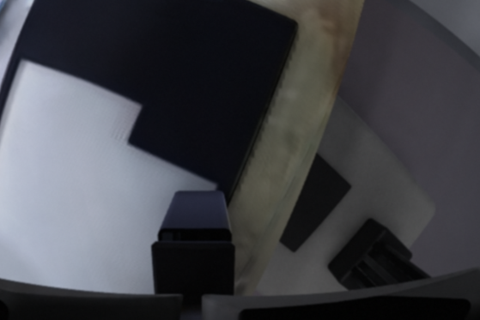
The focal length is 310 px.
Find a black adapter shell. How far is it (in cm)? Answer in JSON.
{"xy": [199, 216], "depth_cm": 10.4}
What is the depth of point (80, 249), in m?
0.145
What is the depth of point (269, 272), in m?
0.661
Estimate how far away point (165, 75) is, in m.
0.141
